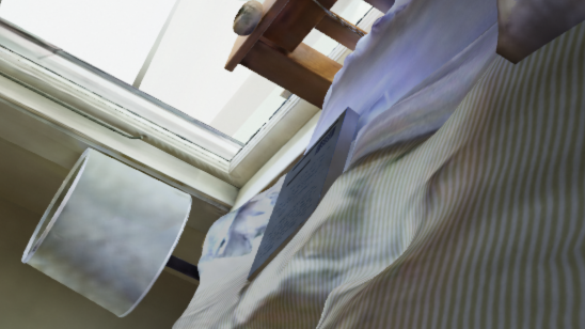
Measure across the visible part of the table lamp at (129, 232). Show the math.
True span: about 26.4 cm
Opposite edges: (91, 299), (159, 180)
Span in pixels = sqrt((159 - 91)^2 + (299 - 180)^2) = 137 px
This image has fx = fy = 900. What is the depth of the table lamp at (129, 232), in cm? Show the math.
Depth = focal length * true span / span in pixels = 900 * 26.4 / 137 = 173.4 cm
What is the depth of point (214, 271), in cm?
109.8
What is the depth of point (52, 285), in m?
2.129
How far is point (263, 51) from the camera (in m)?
1.317
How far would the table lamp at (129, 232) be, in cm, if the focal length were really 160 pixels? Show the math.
Depth = focal length * true span / span in pixels = 160 * 26.4 / 137 = 30.8 cm
